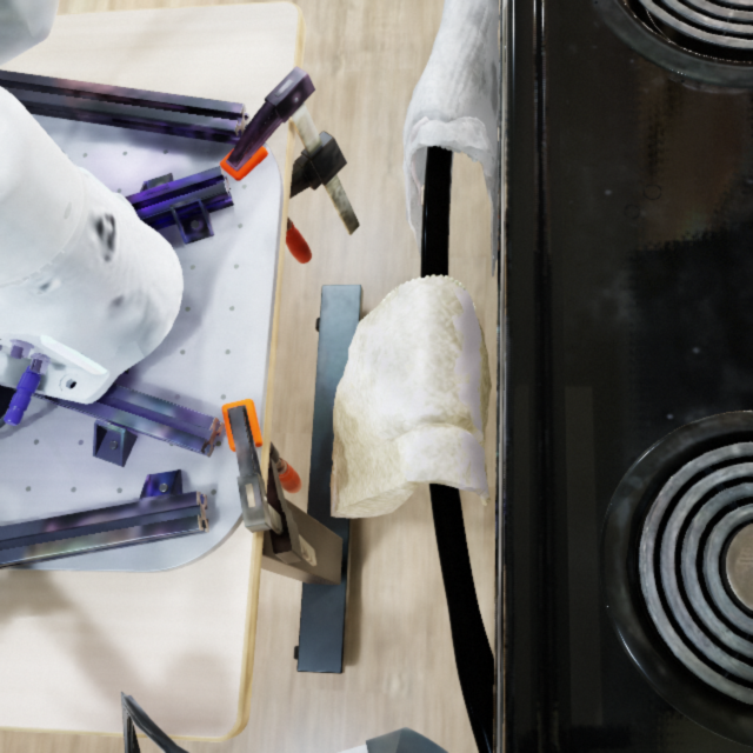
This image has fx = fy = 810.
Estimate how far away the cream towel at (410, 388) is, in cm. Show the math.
Actual size ~ 16.3 cm
Endpoints: (410, 496), (412, 279)
Size in the image = sqrt((412 - 410)**2 + (496 - 279)**2) = 217 px
Depth = focal length * actual size / size in the image = 810 * 16.3 / 217 = 60.8 cm
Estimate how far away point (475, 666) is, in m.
0.537
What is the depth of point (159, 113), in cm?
74.9
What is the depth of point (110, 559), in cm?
65.0
